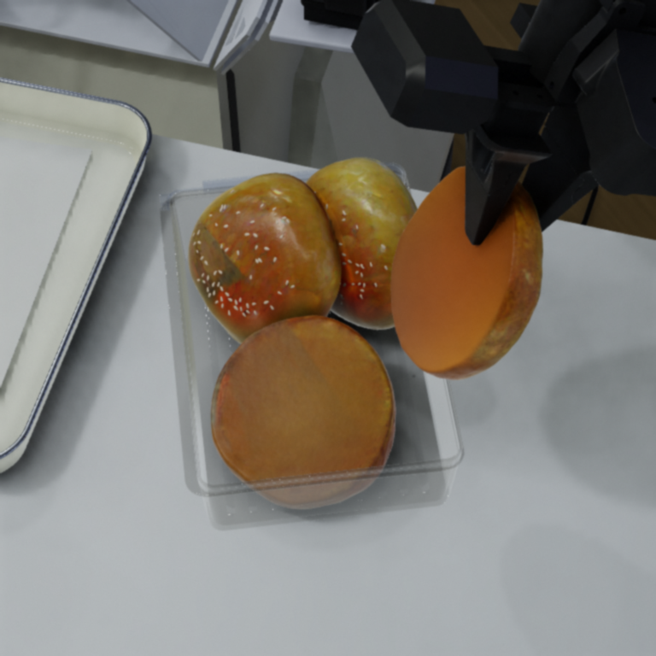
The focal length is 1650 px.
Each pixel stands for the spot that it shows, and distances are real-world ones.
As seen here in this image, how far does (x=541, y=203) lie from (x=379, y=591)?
0.218 m

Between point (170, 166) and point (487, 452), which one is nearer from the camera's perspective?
point (487, 452)

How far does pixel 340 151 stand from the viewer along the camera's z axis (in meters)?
1.629

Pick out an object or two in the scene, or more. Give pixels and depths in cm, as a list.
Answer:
- cream baking tray [95, 235]: 94.9 cm
- brown sesame hamburger bun [233, 250]: 87.2 cm
- plain hamburger bun [443, 315]: 75.6 cm

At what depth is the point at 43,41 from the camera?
1.407 m

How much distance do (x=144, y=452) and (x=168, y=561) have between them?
0.066 meters

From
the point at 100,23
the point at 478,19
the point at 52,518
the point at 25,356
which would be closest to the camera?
the point at 52,518

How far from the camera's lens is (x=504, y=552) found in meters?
0.836

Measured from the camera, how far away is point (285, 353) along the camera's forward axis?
0.851m

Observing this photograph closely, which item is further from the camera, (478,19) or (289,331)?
(478,19)

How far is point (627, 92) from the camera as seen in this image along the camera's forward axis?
0.629 metres

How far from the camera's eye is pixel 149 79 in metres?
1.402

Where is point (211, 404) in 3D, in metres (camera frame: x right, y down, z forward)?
(-0.060, 0.039, 0.847)

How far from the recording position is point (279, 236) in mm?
858

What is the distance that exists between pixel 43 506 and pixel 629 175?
1.220 feet

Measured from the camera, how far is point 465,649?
80.5cm

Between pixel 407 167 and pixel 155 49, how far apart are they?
1.621ft

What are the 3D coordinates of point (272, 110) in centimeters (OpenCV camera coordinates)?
(-5.2, -20.4, 154.8)
